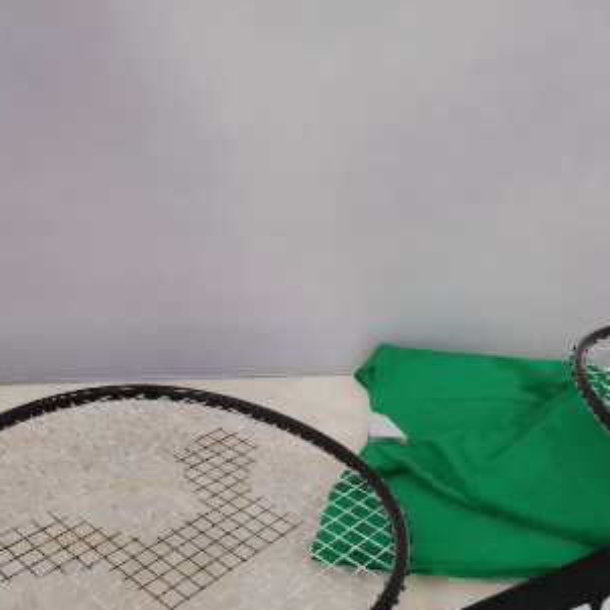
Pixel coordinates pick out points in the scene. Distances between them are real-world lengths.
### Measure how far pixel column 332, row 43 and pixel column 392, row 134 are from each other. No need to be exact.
Estimated: 0.07 meters.

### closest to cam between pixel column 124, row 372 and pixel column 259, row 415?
Pixel column 259, row 415 is in front.

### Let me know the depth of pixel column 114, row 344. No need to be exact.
Its depth is about 0.62 meters.

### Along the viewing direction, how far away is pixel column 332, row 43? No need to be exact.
About 0.54 meters.

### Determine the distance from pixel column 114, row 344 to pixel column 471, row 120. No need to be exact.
They're about 0.31 meters apart.

